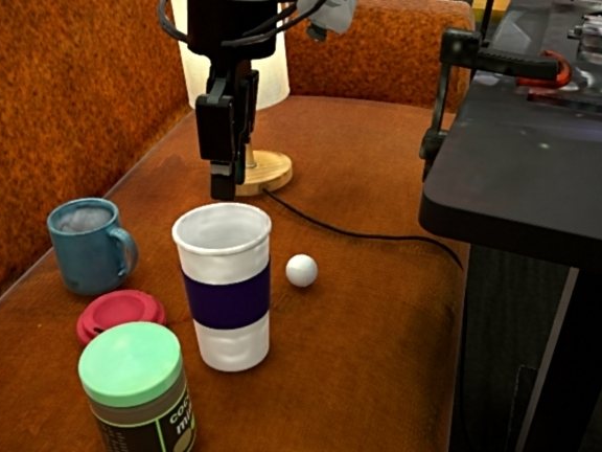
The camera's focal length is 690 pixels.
is the spot at x=26, y=82 closer than 2300 millimetres to the camera
Return a boolean.
Answer: True
Which is nearer in depth, the spot at x=302, y=88 or the spot at x=16, y=285?
Answer: The spot at x=16, y=285.
Taking the spot at x=247, y=44 as the reference, how far behind it is the spot at x=214, y=239 in depth?
Answer: 147 millimetres.
What is the distance between the camera and the blue mug near x=92, y=248?
Answer: 765 millimetres.
The spot at x=472, y=62 and the spot at x=164, y=45: which one is nearer to the camera?
Answer: The spot at x=472, y=62.
how far is the blue mug near x=92, y=248 from the spot at x=302, y=88 in real life
Answer: 713 millimetres.
Now find how far the spot at x=247, y=44 is from the spot at x=16, y=285.
Answer: 498 millimetres.
